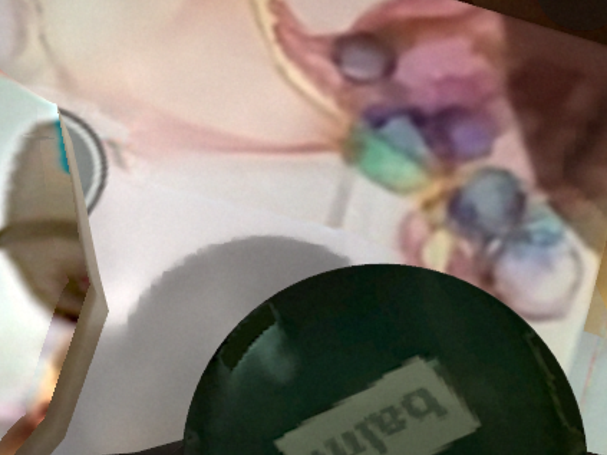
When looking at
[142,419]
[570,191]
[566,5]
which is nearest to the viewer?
[142,419]

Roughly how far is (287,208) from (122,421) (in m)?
0.078

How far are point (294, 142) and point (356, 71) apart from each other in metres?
0.032

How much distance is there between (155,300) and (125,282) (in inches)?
0.42

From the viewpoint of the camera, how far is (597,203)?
0.315m

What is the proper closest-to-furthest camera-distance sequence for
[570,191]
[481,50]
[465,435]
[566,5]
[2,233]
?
1. [465,435]
2. [2,233]
3. [570,191]
4. [481,50]
5. [566,5]

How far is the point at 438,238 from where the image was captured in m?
0.311

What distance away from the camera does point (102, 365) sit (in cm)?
29.8

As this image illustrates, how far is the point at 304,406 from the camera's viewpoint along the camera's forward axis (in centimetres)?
21.4

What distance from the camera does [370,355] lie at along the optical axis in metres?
0.218

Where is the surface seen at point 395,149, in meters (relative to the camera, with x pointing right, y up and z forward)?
(0.028, 0.024, 0.324)

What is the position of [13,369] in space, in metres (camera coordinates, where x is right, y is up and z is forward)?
(-0.071, -0.035, 0.263)

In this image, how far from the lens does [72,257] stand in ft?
0.926

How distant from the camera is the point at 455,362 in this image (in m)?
0.217

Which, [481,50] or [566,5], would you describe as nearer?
[481,50]

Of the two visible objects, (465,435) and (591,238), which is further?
(591,238)

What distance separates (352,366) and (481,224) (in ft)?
0.356

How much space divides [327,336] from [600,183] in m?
0.133

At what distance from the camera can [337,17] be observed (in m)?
0.344

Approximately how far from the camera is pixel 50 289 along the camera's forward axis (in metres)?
0.273

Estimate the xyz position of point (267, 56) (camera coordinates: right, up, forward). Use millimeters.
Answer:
(-11, 54, 339)

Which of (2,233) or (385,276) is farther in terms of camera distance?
(2,233)

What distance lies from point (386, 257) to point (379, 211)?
1.5 centimetres
